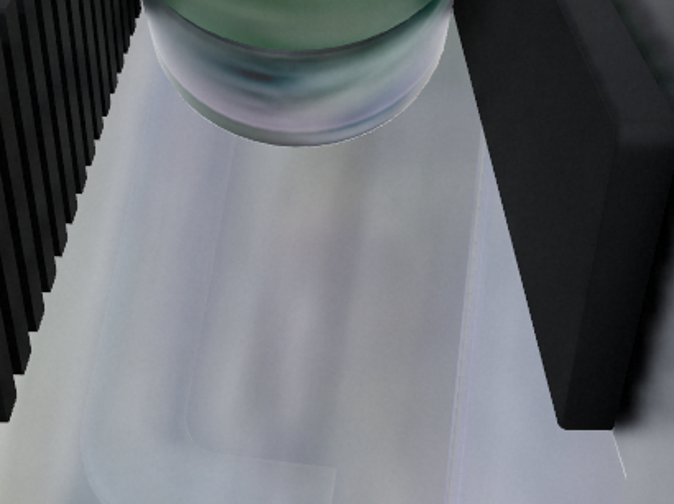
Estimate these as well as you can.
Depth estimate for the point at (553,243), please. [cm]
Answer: Approx. 6.7 centimeters
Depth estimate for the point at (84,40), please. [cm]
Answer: Approx. 8.6 centimeters
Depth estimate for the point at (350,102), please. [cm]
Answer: Approx. 11.0 centimeters
